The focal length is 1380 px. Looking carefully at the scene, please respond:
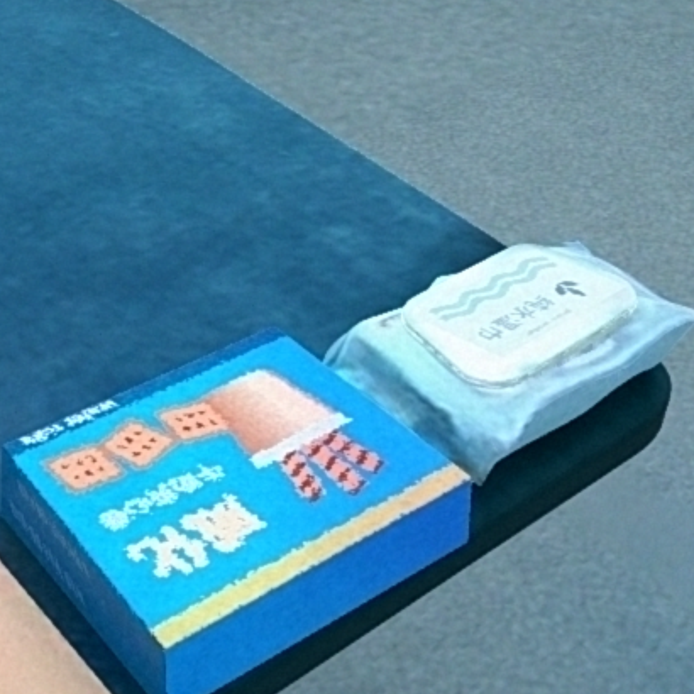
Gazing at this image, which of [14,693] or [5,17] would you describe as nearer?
[14,693]

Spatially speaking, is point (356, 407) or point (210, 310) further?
point (210, 310)

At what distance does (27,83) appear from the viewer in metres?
0.966

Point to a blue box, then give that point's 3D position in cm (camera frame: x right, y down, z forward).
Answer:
[258,554], at (-3.8, 8.8, 58.7)

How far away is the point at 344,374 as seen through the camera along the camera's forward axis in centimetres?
71.7

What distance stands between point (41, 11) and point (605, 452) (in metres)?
0.586

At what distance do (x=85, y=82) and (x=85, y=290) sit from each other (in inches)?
9.64

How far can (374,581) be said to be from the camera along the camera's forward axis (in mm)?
626

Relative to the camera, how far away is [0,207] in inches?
33.33

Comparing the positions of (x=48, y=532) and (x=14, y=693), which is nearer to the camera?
(x=14, y=693)

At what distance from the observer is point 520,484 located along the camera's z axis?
2.289 ft

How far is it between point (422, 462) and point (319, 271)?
0.213 metres

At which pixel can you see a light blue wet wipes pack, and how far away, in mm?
(432,369), 692 mm

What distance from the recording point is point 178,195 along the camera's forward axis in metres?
0.871

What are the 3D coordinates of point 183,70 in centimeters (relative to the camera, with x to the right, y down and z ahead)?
(-11.9, -20.2, 99.6)

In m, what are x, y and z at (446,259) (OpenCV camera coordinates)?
(0.059, -0.053, 0.839)

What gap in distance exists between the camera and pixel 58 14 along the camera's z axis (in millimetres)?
1051

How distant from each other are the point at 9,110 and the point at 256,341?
345 mm

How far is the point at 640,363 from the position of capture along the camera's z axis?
753mm
